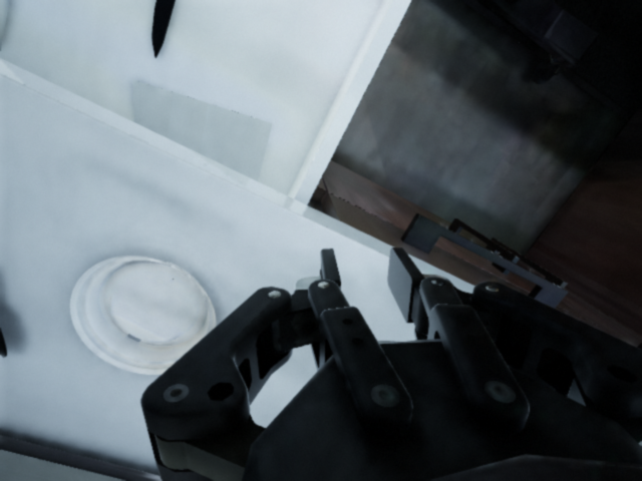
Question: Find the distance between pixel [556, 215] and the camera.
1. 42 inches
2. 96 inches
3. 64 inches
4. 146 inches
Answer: 1

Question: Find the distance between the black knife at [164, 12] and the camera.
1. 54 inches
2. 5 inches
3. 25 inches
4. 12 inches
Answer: 4

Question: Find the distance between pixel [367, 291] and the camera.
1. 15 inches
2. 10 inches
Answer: 2

